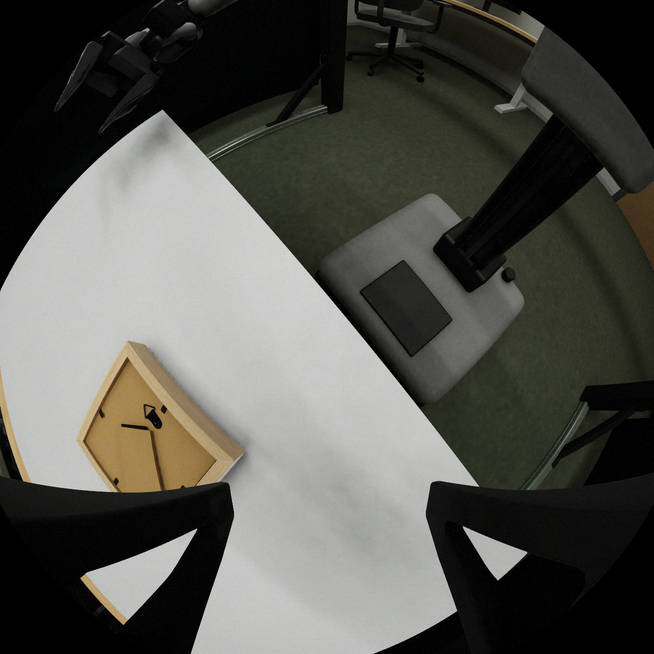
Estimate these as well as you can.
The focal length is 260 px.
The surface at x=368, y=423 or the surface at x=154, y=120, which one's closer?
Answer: The surface at x=368, y=423.
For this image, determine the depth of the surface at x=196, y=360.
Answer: 0.179 m.
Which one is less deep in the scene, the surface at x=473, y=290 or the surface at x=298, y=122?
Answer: The surface at x=473, y=290.
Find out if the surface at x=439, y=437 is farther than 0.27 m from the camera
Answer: No.
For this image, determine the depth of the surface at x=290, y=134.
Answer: 0.982 m.
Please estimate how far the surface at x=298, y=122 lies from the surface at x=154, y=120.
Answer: 1.018 m.
